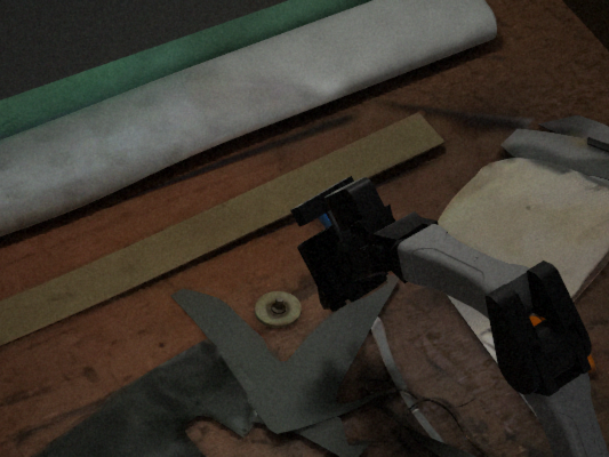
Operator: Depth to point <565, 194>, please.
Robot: 2.57 m
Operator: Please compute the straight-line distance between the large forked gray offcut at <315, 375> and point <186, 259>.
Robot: 0.28 m
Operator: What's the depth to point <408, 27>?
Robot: 2.77 m
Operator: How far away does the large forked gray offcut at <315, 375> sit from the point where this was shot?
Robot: 2.35 m
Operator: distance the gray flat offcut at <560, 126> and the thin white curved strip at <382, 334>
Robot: 0.52 m
